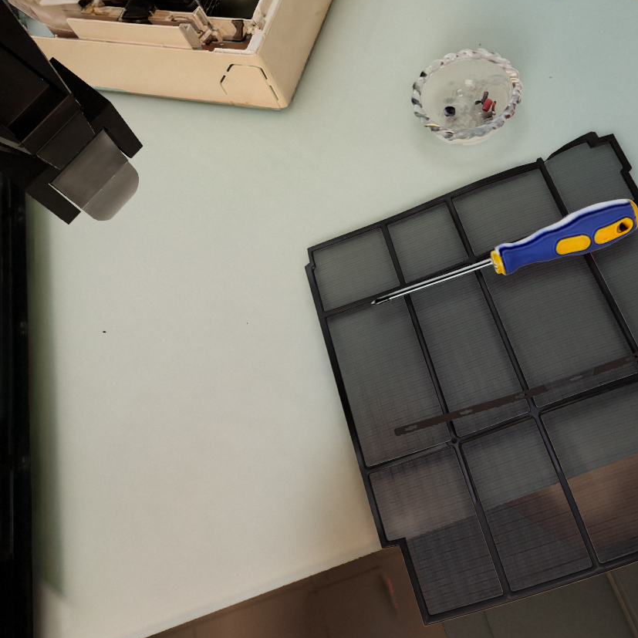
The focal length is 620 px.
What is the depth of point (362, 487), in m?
0.445
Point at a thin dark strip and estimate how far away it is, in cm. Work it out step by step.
Location: (508, 400)
Edges: (395, 432), (546, 388)
Size in the image = √((546 - 395)² + (432 - 388)²) = 157 px
Physical size ≈ 10.8 cm
Depth = focal length · physical size / size in the image = 620 · 10.8 / 157 = 42.6 cm
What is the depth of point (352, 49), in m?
0.592
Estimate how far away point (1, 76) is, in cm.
17.3
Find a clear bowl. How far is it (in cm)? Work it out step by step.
Location: (433, 82)
Edges: (430, 130), (502, 58)
Size in the image = √((502 - 430)² + (130 - 58)²) = 102 px
Physical size ≈ 8.6 cm
Depth = focal length · physical size / size in the image = 620 · 8.6 / 102 = 52.3 cm
